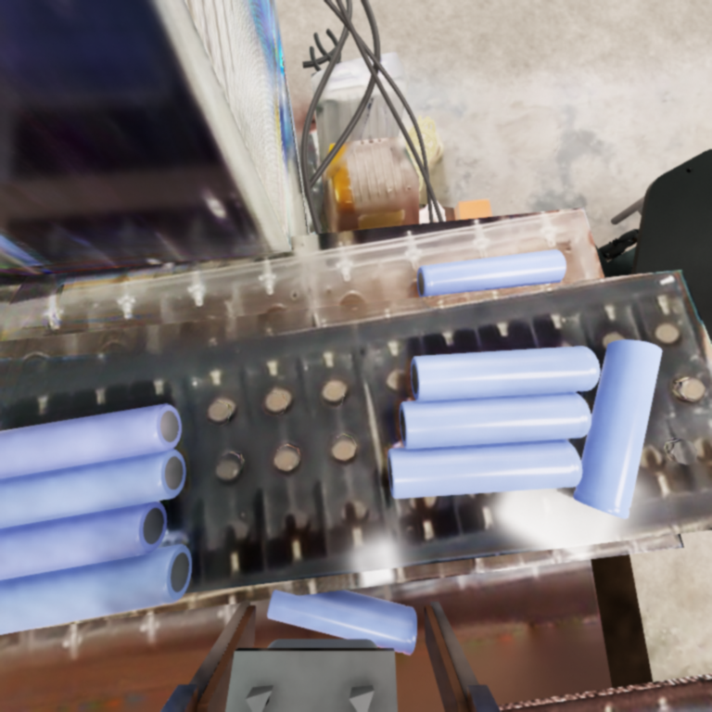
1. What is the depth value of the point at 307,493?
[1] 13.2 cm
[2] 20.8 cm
[1]
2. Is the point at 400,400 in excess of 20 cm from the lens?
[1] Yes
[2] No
[2]
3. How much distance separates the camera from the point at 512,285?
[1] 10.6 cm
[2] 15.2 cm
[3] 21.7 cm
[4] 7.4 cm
[2]
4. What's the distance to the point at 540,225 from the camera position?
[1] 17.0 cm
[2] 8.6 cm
[1]
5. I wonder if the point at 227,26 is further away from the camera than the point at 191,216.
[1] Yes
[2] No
[2]
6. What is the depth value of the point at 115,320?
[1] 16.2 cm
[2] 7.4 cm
[1]
